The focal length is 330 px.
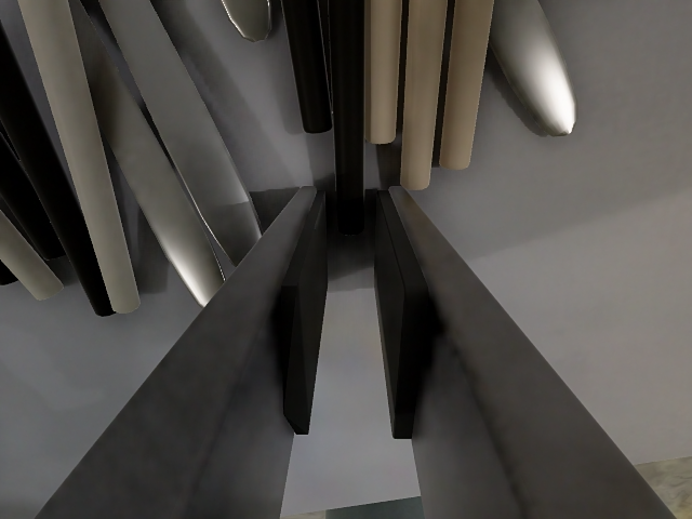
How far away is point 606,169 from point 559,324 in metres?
0.05

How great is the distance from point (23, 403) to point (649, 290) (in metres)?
0.22

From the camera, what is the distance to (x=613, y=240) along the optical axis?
9.4 centimetres

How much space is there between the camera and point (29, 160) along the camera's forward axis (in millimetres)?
75

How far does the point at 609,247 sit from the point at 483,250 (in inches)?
1.38

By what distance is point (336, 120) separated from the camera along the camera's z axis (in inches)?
2.85

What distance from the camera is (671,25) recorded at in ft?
0.24

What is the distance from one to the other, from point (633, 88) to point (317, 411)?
5.20 inches

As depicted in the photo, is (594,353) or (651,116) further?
(594,353)

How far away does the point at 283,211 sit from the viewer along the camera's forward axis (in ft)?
0.22

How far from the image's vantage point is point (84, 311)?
0.350 feet

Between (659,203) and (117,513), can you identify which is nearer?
(117,513)

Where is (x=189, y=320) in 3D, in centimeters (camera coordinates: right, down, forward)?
(-5.0, 2.0, 10.8)

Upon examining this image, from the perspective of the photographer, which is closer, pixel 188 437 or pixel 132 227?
pixel 188 437

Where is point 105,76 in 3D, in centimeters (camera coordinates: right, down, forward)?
(-5.0, -3.8, 7.0)

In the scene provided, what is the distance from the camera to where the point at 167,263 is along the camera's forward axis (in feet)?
0.32

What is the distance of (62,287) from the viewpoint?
3.92 inches
